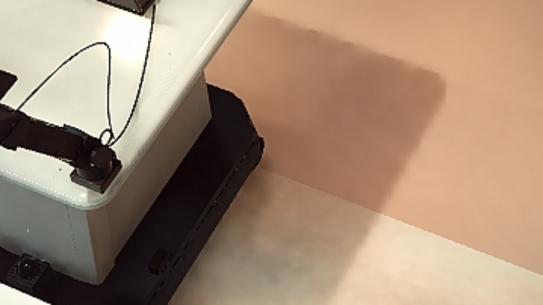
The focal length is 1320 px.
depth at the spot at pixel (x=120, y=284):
299 cm
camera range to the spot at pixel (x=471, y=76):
346 cm
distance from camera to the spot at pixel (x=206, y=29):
261 cm
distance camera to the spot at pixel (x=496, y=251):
313 cm
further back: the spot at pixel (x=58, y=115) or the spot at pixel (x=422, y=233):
the spot at pixel (x=422, y=233)
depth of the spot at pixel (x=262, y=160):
334 cm
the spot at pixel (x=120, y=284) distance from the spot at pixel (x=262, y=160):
55 cm
